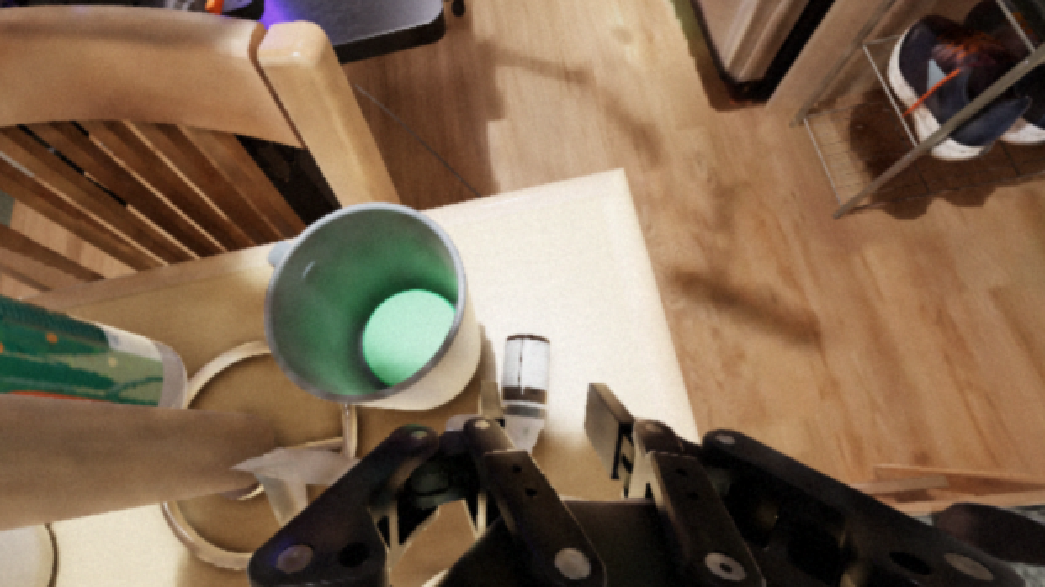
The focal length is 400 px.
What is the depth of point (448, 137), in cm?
122.9
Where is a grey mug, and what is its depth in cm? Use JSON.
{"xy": [317, 355], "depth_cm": 19.5}
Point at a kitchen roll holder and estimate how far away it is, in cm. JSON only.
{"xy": [209, 552], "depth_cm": 23.1}
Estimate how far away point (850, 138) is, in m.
1.038
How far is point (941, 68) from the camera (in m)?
0.739
